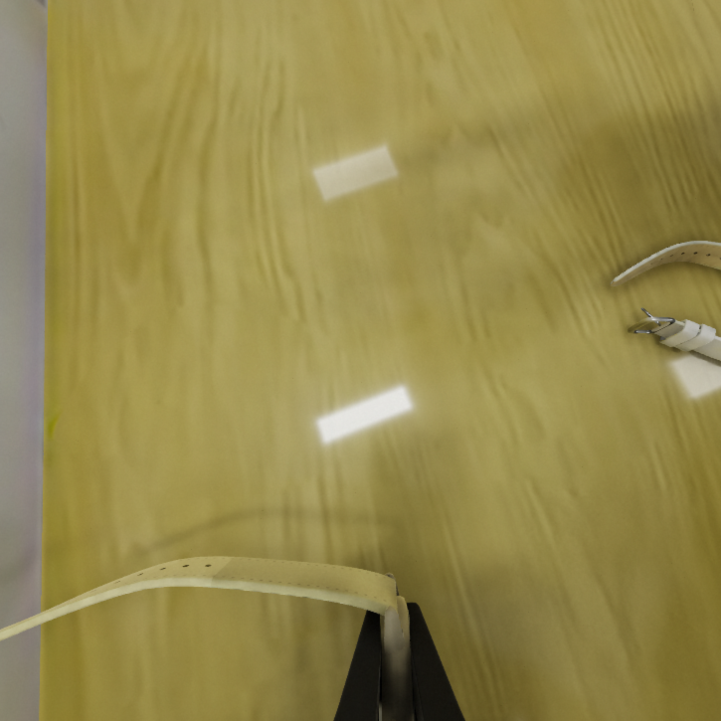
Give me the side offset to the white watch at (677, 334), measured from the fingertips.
Around 13.0 centimeters right.
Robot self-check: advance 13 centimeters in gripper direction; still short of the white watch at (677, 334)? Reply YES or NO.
NO.
